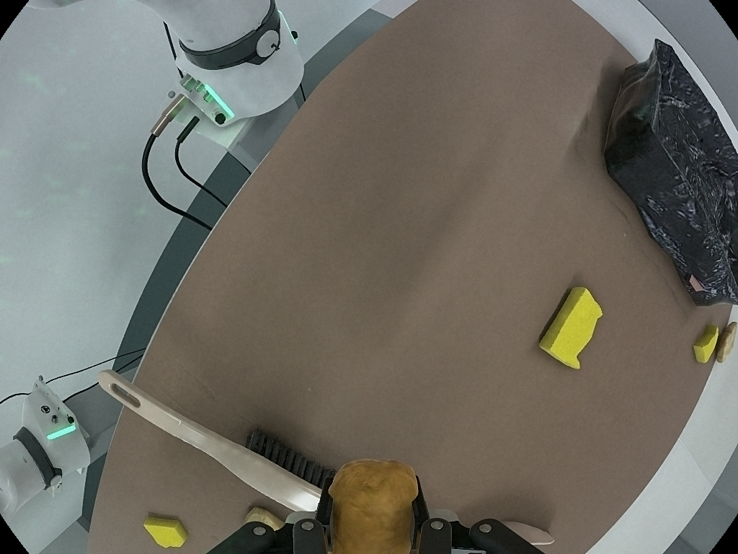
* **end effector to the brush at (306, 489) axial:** 8.9 centimetres
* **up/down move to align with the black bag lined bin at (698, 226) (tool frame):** up 17.2 centimetres
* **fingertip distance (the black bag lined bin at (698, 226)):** 42.6 centimetres
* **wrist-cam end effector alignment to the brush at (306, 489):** left 5.7 centimetres, down 7.5 centimetres
